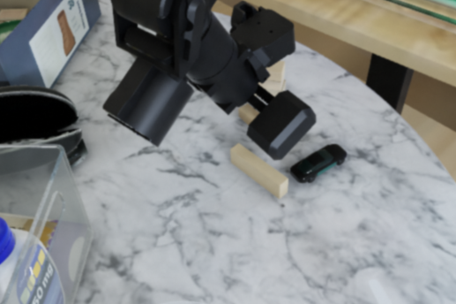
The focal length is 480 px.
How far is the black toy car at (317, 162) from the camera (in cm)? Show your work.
Real size ≈ 2.5 cm
Opposite edges: (312, 153), (324, 172)
Apparent size = √((324 - 312)² + (172 - 153)²) = 22 px
Distance = focal length × real size / apparent size = 480 × 2.5 / 22 = 54.5 cm
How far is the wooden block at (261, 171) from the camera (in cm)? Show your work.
Real size ≈ 7.8 cm
Opposite edges: (231, 149), (287, 191)
Apparent size = √((287 - 231)² + (191 - 149)²) = 70 px
Distance = focal length × real size / apparent size = 480 × 7.8 / 70 = 53.5 cm
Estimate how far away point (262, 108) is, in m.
0.483
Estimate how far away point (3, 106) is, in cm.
58.7
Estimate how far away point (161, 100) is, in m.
0.405
